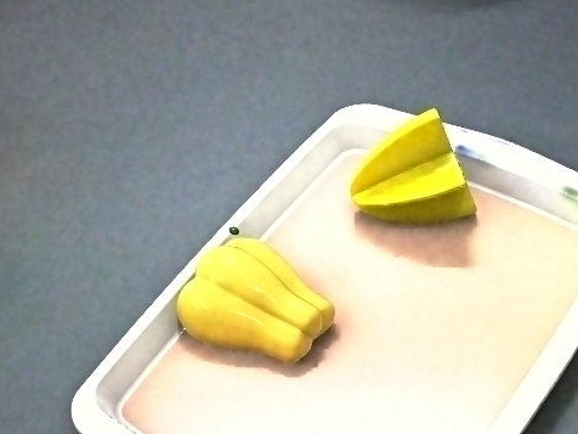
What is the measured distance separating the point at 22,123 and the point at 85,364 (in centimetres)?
15.8

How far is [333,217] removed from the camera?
64.2 centimetres

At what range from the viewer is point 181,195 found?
2.168 ft

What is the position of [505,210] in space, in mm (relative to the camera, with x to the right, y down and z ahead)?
(92, -3, 639)

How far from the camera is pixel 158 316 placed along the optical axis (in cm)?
59.2

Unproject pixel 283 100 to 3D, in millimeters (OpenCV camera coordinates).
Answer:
(-3, -55, 705)

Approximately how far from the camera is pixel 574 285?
0.61 meters

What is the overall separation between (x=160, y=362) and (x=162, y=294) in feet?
0.09

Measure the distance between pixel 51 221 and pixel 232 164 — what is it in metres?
0.09

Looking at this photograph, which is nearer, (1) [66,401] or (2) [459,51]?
(1) [66,401]

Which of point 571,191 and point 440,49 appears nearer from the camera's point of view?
point 571,191

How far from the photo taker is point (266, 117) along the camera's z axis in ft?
2.28

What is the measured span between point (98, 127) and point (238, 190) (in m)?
0.08

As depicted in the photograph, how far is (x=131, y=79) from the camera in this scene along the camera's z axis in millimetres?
722

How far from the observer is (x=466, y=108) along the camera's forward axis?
69.3 cm

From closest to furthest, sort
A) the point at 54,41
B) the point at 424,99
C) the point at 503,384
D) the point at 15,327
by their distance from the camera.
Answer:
1. the point at 503,384
2. the point at 15,327
3. the point at 424,99
4. the point at 54,41

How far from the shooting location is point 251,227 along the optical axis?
0.63 meters
